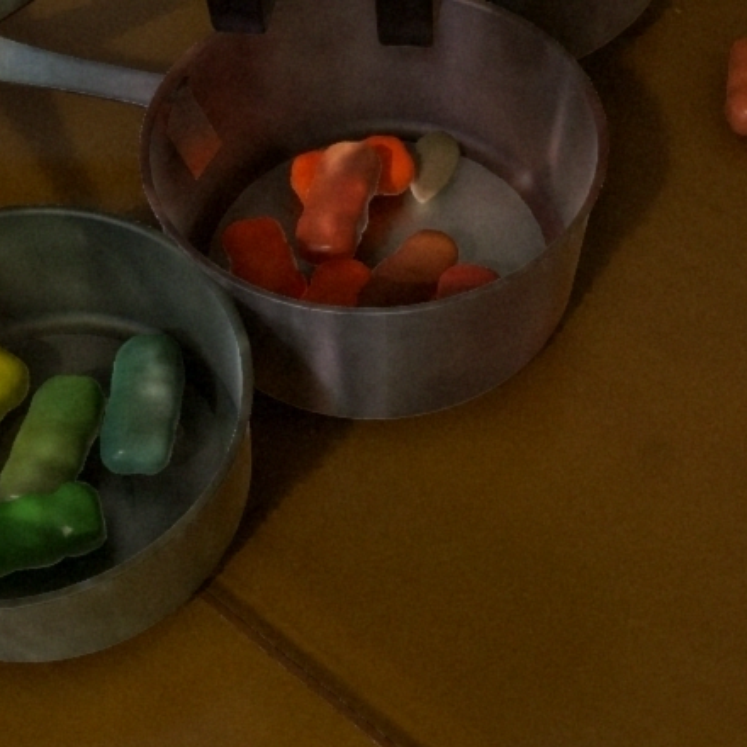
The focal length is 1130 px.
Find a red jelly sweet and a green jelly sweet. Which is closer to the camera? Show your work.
Red jelly sweet: at (342, 206), depth ≈ 19.1 cm
Green jelly sweet: at (2, 537), depth ≈ 16.2 cm
Compare the depths: 16.2 < 19.1
Closer to the camera: green jelly sweet
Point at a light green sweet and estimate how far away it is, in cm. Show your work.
Location: (70, 411)
Endpoints: (20, 428), (86, 455)
Size in pixels = √((86 − 20)² + (455 − 428)²) = 71 px
Actual size ≈ 1.1 cm
Distance from the camera = focal length × actual size ÷ size in pixels = 1130 × 1.1 ÷ 71 = 17.5 cm
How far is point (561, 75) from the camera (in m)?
0.185
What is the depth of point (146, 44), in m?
0.236
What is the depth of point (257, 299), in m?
0.160
